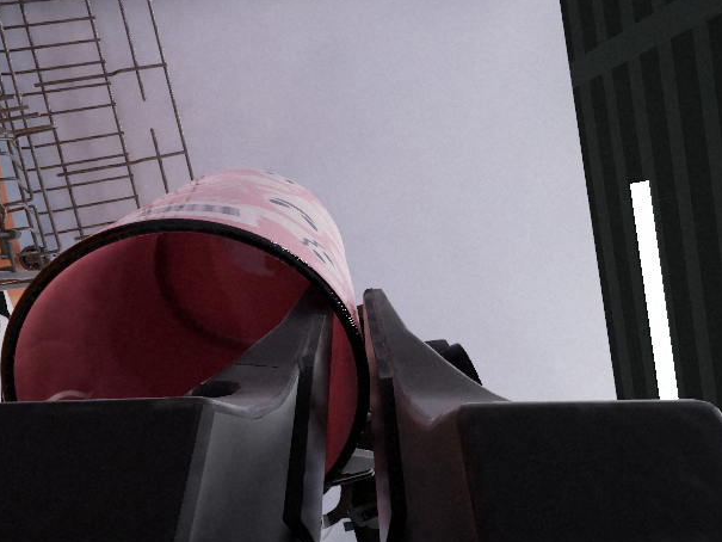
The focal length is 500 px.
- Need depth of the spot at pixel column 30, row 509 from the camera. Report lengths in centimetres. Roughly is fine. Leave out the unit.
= 3
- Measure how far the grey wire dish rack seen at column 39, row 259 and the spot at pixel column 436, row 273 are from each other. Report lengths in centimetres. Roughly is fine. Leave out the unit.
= 59
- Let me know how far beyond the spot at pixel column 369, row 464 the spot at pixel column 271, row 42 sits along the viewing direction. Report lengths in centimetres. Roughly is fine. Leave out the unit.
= 57
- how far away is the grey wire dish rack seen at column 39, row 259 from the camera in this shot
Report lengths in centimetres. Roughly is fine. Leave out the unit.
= 61
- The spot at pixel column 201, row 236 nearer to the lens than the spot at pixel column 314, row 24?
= Yes.
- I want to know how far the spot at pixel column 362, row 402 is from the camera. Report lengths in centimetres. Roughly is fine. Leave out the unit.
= 12
